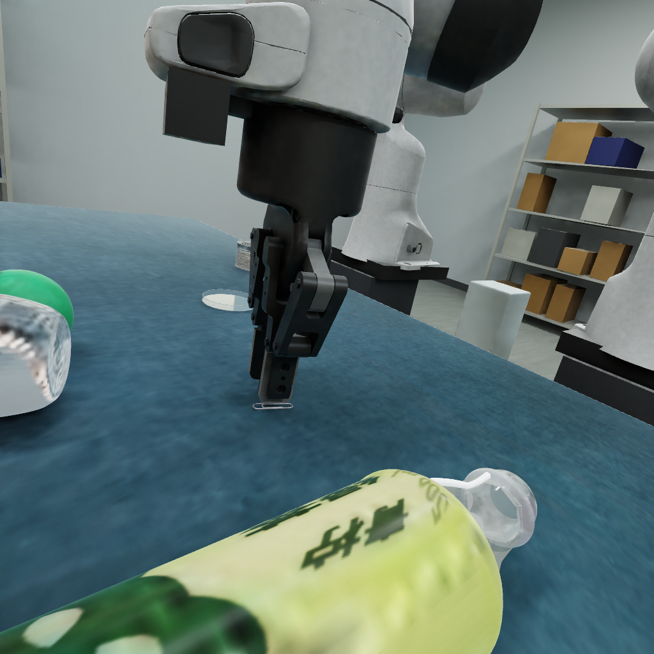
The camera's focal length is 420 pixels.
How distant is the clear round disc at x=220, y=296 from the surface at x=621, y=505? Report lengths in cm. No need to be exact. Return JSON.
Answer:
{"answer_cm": 43}
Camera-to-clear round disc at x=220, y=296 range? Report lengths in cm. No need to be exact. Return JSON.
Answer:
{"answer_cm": 51}
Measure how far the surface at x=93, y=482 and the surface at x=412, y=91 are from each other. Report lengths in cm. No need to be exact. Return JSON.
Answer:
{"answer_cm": 77}
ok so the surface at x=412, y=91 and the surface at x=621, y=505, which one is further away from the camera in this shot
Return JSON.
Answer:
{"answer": "surface at x=412, y=91"}
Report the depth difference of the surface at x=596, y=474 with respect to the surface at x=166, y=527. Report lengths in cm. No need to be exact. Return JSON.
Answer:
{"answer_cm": 10}
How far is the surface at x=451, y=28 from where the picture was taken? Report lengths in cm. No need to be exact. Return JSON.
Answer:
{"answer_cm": 26}
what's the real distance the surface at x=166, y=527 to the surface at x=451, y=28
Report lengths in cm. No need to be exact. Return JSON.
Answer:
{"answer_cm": 32}
